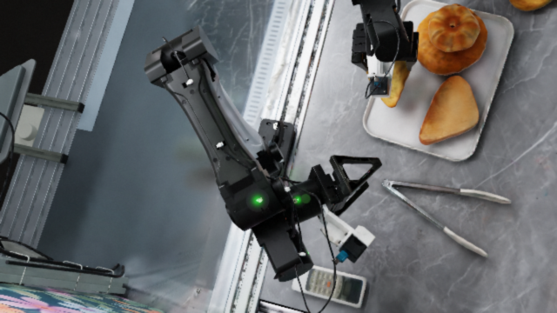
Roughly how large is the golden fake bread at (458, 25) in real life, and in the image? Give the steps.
Physical size ≈ 9.3 cm
Edge pixels: (428, 32), (478, 22)
Size in the image = √((478 - 428)² + (32 - 22)²) = 51 px
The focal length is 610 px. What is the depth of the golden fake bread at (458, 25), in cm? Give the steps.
Depth = focal length × physical size / size in the image = 610 × 9.3 / 51 = 111.2 cm
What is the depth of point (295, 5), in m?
1.31
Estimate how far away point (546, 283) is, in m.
1.06
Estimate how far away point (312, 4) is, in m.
1.32
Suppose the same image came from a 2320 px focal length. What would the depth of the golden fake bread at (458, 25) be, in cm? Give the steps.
Depth = focal length × physical size / size in the image = 2320 × 9.3 / 51 = 423.1 cm
